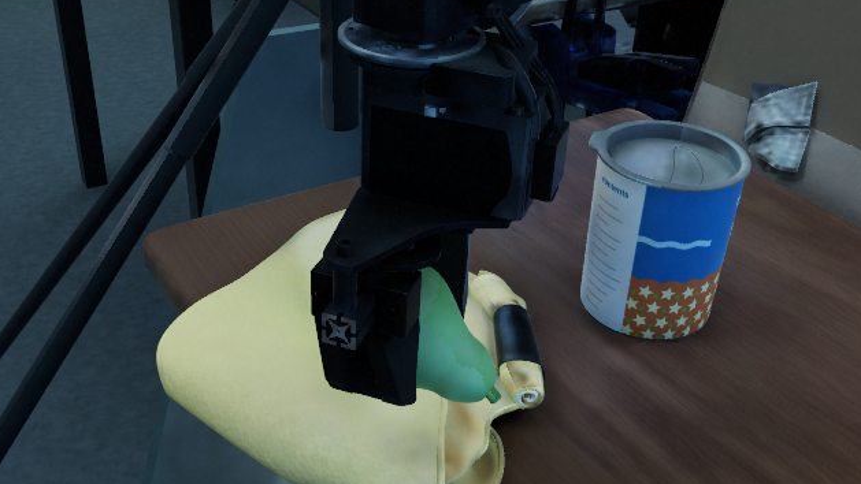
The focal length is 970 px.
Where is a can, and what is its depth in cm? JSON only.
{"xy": [687, 198], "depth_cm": 39.7}
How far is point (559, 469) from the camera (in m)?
0.362
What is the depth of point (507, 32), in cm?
26.2
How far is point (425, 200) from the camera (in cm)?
27.3
